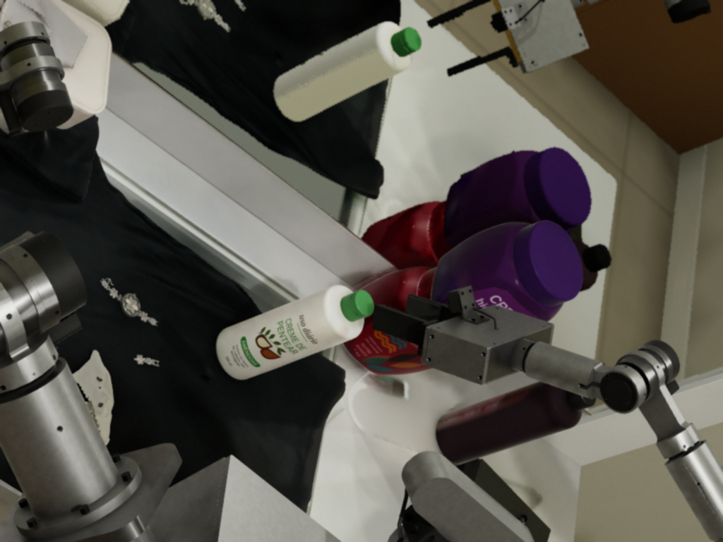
The silver watch located at 132,310 is how far from the camera?
Answer: Close to 8.5ft.
Camera distance of the dark purple bottle located at 484,425?
Answer: It's roughly 9.5ft from the lens.
please estimate depth for the point at 313,335
Answer: The camera is 8.5ft from the point at 313,335.
Tell me the distance between the camera and the point at 229,521.
Answer: It's about 6.4ft away.
